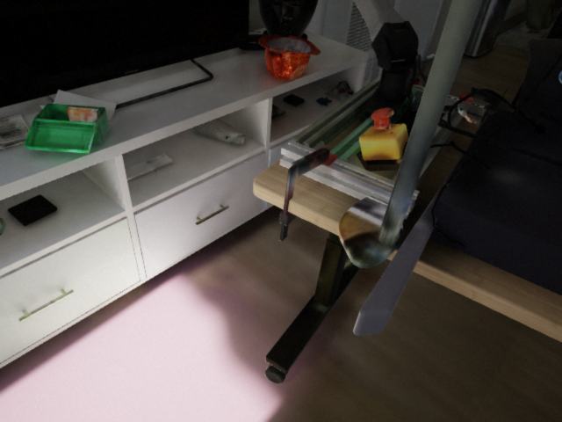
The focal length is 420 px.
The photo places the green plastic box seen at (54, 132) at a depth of 97 centimetres.
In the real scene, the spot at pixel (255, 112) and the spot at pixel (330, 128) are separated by 63 centimetres, point to point.
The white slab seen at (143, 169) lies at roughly 128 centimetres from the camera.
